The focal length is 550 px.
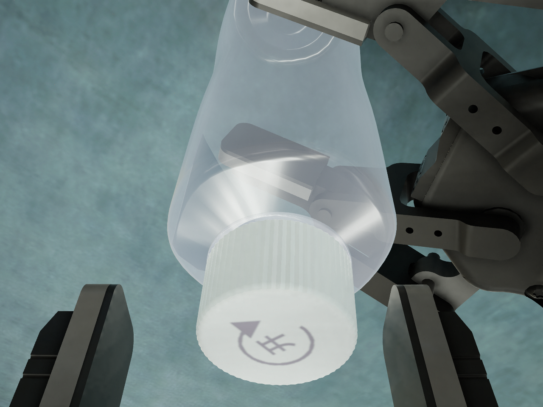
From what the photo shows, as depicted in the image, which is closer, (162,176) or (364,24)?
(364,24)

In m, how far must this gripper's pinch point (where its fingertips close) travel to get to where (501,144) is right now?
0.086

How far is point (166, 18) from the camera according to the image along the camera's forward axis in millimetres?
246

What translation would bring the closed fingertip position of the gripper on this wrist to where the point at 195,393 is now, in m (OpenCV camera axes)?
(-0.058, 0.126, 0.319)

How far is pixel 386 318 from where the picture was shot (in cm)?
12.1

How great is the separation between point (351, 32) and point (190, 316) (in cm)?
26.6

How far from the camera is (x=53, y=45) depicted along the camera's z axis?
0.255 metres

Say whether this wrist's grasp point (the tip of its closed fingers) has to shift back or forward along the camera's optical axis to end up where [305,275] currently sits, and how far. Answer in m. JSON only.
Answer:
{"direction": "back", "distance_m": 0.019}

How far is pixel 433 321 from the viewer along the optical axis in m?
0.104

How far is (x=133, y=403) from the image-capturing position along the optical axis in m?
0.448

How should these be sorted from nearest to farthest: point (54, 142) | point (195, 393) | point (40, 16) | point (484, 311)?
1. point (40, 16)
2. point (54, 142)
3. point (484, 311)
4. point (195, 393)

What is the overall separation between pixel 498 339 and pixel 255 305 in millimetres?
343

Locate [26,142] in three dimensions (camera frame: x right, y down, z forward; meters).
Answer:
(-0.129, -0.032, 0.289)

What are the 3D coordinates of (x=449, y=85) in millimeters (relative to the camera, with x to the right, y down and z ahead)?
(48, -32, 150)

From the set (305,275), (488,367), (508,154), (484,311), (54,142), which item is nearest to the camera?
(305,275)

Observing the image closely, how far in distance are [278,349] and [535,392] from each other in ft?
1.319

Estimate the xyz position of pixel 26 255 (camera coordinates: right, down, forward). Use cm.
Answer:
(-15.2, 3.2, 34.2)

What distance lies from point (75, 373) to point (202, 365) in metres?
0.331

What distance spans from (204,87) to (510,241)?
0.530 feet

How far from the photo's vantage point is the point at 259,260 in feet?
0.334

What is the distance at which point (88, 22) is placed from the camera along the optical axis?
9.76 inches

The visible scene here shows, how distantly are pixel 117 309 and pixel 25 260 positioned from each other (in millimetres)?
263

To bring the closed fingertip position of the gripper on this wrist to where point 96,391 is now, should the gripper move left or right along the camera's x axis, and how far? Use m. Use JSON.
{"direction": "left", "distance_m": 0.029}

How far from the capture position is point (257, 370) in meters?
0.112

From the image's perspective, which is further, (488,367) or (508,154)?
(488,367)

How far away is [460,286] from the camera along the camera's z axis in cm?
20.0
